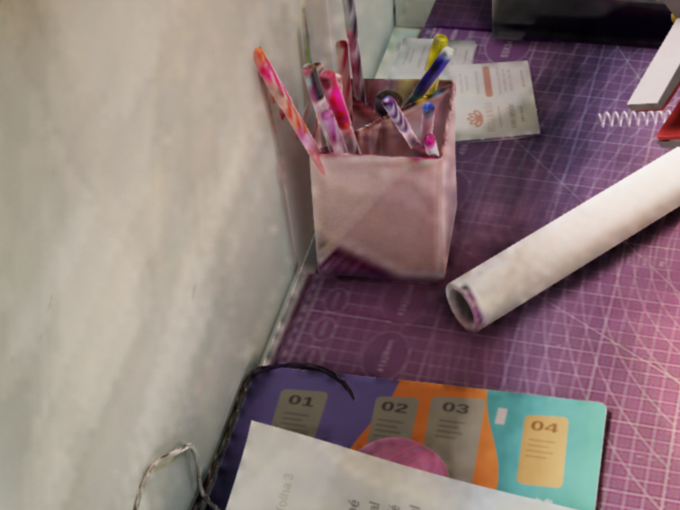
If I'm looking through this camera, how far away is the purple marbled pen located at (389, 102)?
Answer: Approximately 84.8 cm
If I'm looking through this camera, how far away is the surface at (514, 48)?
Answer: Approximately 114.6 cm
If I'm looking through this camera, how far away is the white printed card located at (489, 100)?
Answer: Approximately 109.5 cm
If I'm looking through this camera, how far away is the surface at (413, 60)?
Answer: Approximately 114.0 cm
If I'm looking through this camera, how far away is the blue-white marker located at (433, 71)?
Answer: Approximately 92.4 cm
If I'm looking through this camera, how far away is the pink-orange pen located at (313, 152)?
Answer: Approximately 90.1 cm
